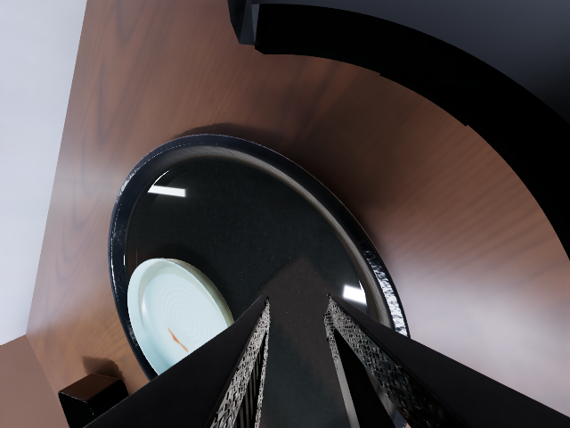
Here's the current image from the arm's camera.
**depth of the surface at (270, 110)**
14.1 centimeters

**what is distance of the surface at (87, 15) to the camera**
21.6 centimeters

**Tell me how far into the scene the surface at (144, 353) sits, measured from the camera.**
23.5 centimeters

